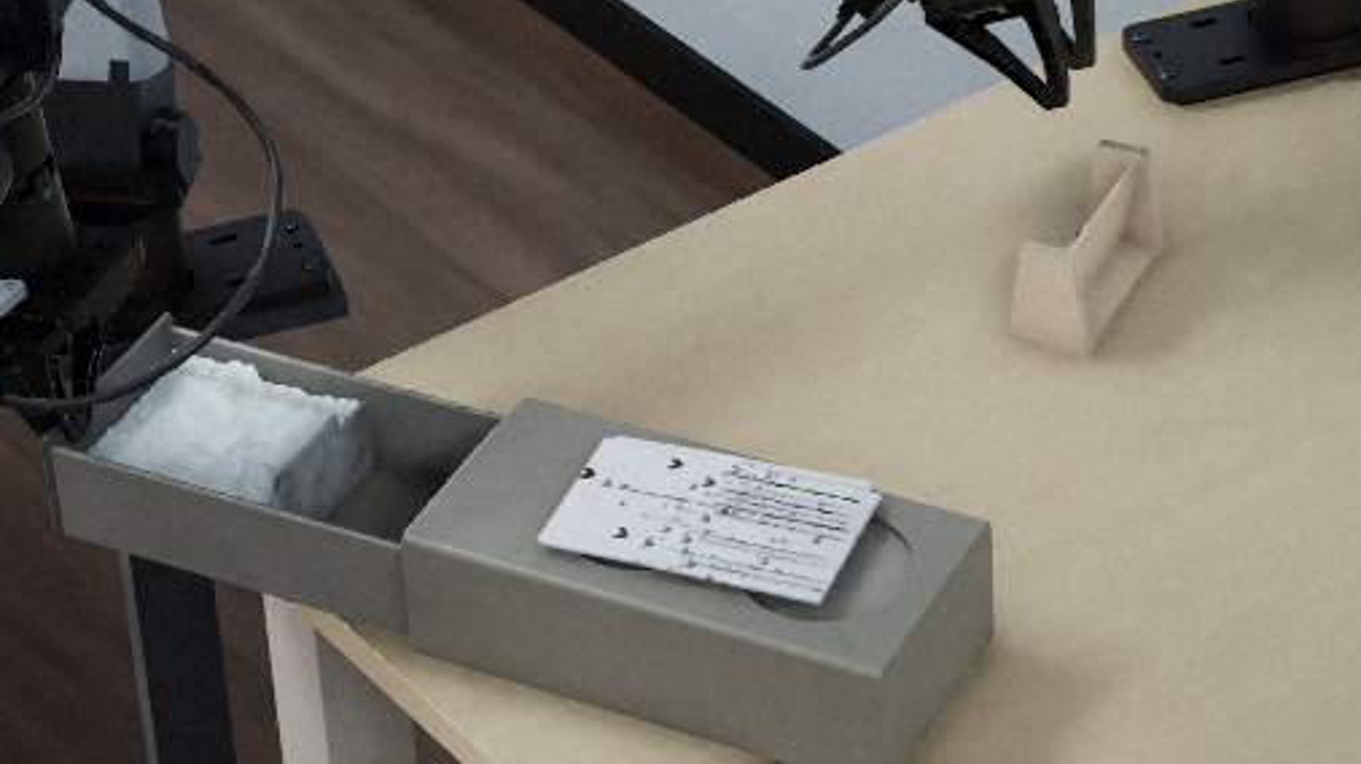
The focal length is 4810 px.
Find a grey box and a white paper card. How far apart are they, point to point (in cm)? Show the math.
Grey box: pixel (429, 469), depth: about 232.5 cm
White paper card: pixel (652, 520), depth: about 218.5 cm
Difference in the image plane: about 11.4 cm
Depth difference = 232.5 - 218.5 = 14.0 cm
Distance = sqrt(difference in the image plane^2 + depth difference^2) = sqrt(11.4^2 + 14.0^2) = 18.1 cm
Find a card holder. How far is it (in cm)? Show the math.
Pixel: (1114, 246)
Opposite edges: (1026, 344), (1151, 164)
Apparent size = sqrt((1151 - 1026)^2 + (344 - 164)^2) = 219 px
Actual size: about 11.8 cm
Depth = focal length * actual size / apparent size = 4810 * 11.8 / 219 = 259.2 cm
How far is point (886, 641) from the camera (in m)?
2.12
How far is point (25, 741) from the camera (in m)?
3.32
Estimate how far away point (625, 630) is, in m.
2.16
